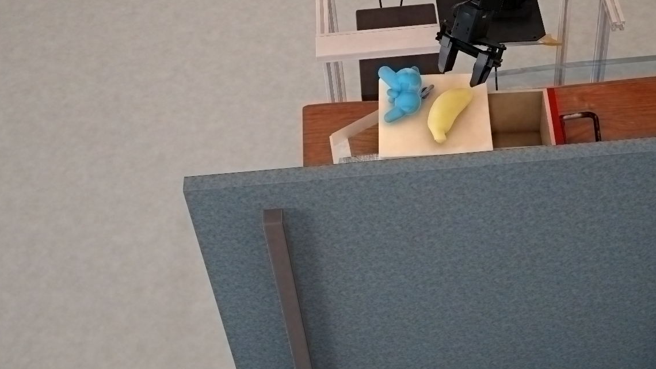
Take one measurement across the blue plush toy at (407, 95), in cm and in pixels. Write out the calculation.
Real span ≈ 6.2 cm
Opposite edges: (404, 68), (410, 114)
Span in pixels = √((410 − 404)² + (114 − 68)²) = 46 px
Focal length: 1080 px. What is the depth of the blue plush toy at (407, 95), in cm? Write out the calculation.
Distance from the camera = focal length × real span / span in pixels = 1080 × 6.2 / 46 = 145.6 cm
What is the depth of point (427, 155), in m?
1.414
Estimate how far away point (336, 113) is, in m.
1.622
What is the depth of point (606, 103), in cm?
159.5
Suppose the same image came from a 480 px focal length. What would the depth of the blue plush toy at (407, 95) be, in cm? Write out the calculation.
Distance from the camera = focal length × real span / span in pixels = 480 × 6.2 / 46 = 64.7 cm
